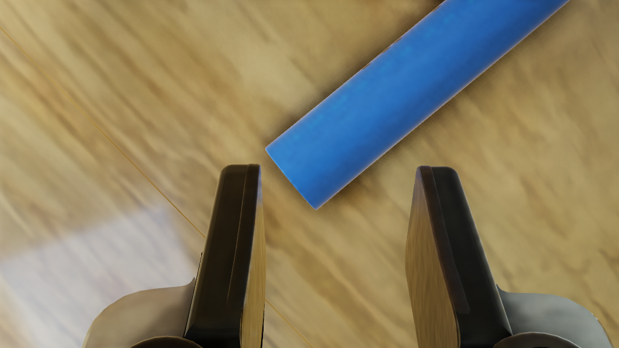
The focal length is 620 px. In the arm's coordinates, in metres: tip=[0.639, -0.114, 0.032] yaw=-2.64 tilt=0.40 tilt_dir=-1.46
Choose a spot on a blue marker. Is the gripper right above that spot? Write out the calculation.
Blue marker: at (371, 100)
Spot straight below the gripper: (312, 184)
Gap right in the image: about 0.013 m
Gap up in the image: about 0.017 m
Image right, in the arm's axes = (cos(yaw), sin(yaw)) = (cos(-2.64), sin(-2.64)) = (-0.877, -0.481)
Image up, in the arm's axes = (-sin(yaw), cos(yaw)) = (0.481, -0.877)
Move = gap right * image right + gap up * image up = 0.013 * (-0.877, -0.481) + 0.017 * (0.481, -0.877) = (-0.003, -0.021) m
New position = tip + move = (0.639, -0.114) + (-0.003, -0.021) = (0.636, -0.135) m
Distance to move = sqrt((-0.003)^2 + (-0.021)^2) = 0.021 m
Lined up (within 0.02 m)? 0.021 >= 0.02, so no
